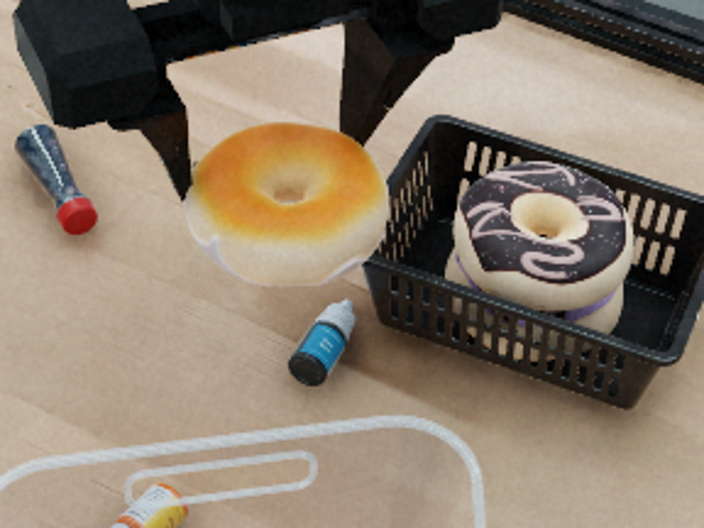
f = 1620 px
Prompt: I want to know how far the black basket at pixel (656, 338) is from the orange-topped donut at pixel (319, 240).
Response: roughly 19.8 centimeters

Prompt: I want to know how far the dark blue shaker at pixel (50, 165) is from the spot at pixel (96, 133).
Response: roughly 5.4 centimeters

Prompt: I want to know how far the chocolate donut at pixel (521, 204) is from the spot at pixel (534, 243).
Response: roughly 3.0 centimeters

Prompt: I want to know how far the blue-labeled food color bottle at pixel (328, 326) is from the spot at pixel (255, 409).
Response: roughly 5.0 centimeters

